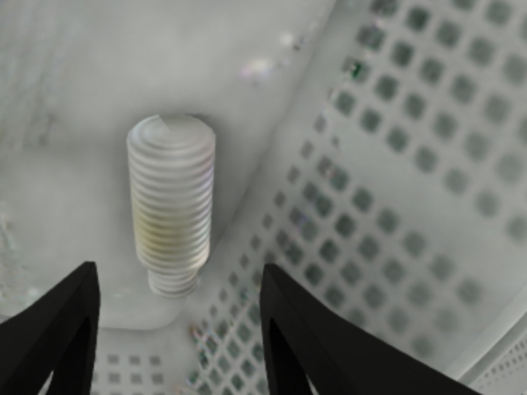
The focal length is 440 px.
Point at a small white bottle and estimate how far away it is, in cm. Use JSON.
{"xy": [179, 196], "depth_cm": 13.9}
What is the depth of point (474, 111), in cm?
10.7
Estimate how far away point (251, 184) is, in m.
0.18
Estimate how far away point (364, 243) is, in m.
0.14
